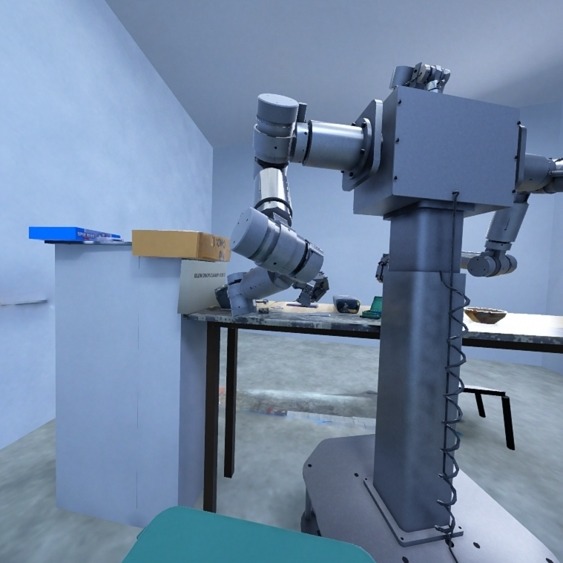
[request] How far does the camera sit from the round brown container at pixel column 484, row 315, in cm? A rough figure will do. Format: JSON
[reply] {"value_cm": 79}
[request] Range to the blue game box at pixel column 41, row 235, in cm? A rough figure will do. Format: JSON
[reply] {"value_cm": 89}
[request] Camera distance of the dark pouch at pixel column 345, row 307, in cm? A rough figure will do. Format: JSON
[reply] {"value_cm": 94}
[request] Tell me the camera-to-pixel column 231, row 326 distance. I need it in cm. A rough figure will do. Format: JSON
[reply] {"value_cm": 92}
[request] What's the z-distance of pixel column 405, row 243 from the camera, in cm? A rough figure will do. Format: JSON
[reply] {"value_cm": 59}
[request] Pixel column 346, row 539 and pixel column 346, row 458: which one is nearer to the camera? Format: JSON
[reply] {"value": "pixel column 346, row 539"}
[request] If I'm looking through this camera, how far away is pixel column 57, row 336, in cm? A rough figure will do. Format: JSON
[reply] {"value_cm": 97}
